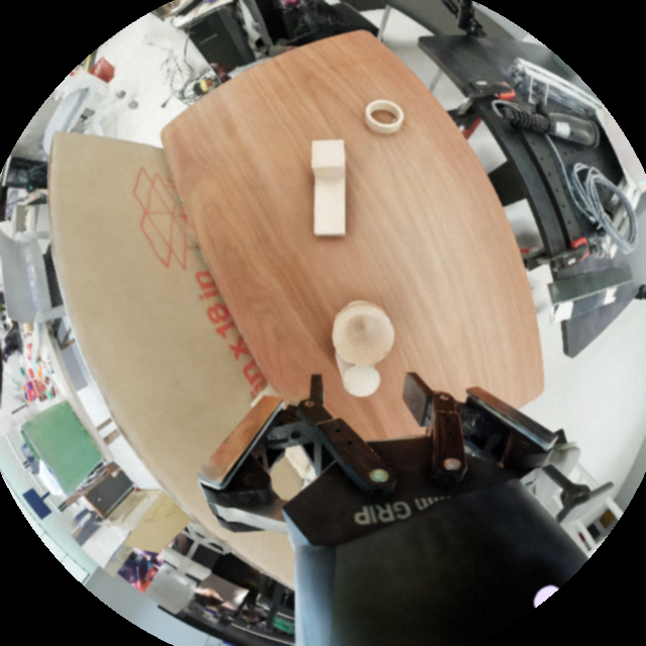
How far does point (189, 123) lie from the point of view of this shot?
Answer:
21.8 cm.
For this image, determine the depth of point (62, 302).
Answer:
65.4 cm.
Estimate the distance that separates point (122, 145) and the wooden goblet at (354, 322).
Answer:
35.5 cm.
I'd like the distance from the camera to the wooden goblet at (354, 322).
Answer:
20.6 cm.
